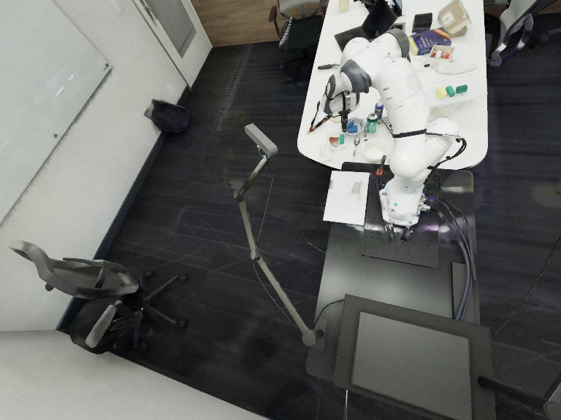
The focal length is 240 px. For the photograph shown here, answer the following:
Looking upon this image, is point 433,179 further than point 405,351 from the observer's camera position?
Yes

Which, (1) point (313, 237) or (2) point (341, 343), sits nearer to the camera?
(2) point (341, 343)

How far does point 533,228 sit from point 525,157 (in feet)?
2.08

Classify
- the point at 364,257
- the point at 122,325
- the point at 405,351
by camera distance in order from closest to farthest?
the point at 405,351 → the point at 364,257 → the point at 122,325

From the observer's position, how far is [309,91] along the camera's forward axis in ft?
5.93

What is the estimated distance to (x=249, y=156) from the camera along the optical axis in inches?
104.94

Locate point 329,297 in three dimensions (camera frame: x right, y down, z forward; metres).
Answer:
(0.216, 0.385, 1.042)

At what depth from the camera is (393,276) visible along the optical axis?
1020 millimetres

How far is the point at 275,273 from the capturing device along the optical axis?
6.700 feet

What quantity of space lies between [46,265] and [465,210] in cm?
200.7

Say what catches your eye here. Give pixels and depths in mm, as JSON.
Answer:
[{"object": "dark grey slab", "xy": [481, 354], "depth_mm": 787}, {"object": "white rectangular sheet", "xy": [348, 194], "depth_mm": 1212}, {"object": "chair", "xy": [522, 14], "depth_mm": 1532}, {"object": "dark grey panel", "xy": [407, 354], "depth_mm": 814}]

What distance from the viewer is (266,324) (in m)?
1.89

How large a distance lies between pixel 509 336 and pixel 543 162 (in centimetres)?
141.9

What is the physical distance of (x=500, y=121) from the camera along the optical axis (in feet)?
7.05

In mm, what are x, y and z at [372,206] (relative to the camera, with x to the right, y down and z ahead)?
(447, -16, 1153)

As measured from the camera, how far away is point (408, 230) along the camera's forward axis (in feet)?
3.45

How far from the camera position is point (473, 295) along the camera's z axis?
930 mm

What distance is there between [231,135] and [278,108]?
2.179 ft
